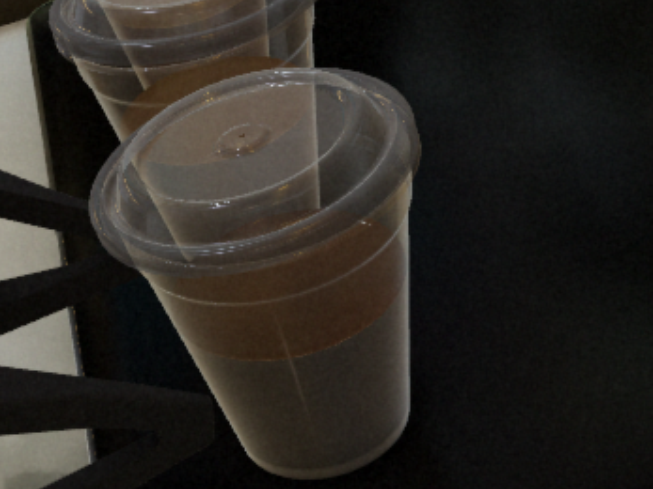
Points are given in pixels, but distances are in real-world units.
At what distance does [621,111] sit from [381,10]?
14.5 cm

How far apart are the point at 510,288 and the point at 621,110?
11.1 cm

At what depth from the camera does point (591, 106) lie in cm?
61.7

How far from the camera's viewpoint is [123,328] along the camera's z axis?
56.2cm

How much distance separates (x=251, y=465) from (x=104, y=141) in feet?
0.71

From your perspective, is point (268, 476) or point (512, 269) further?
point (512, 269)

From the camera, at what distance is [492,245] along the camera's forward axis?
1.833 ft

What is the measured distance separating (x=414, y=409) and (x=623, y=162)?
0.14 metres

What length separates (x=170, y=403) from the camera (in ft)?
1.35

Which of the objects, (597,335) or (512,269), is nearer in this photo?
(597,335)

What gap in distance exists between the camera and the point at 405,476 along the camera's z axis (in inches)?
18.76

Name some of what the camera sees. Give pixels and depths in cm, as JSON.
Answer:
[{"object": "clear plastic lid", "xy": [147, 2], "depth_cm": 51.8}]

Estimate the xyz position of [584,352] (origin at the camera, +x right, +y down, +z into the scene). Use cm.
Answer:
(8.1, 3.4, 50.5)

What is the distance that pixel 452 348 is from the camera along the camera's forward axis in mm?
519

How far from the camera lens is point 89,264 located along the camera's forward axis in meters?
0.50

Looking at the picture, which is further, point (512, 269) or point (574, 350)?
point (512, 269)

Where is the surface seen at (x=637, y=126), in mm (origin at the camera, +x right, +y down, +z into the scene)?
(116, -44, 600)

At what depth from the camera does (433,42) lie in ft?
2.23
